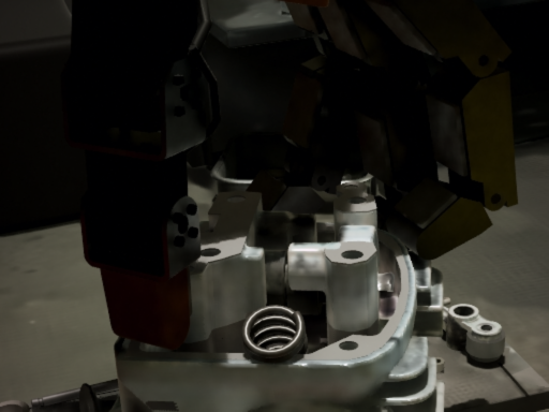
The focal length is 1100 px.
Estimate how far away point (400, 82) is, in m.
0.491
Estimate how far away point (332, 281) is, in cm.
40.6
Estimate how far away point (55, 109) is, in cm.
150.9
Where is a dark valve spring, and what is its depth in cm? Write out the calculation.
Pixel: (248, 335)
Opposite edges: (242, 340), (305, 328)
Apparent size = sqrt((305 - 242)^2 + (340 - 328)^2) = 64 px
Physical size: about 2.3 cm
Distance = focal length * physical size / apparent size = 1100 * 2.3 / 64 = 39.5 cm
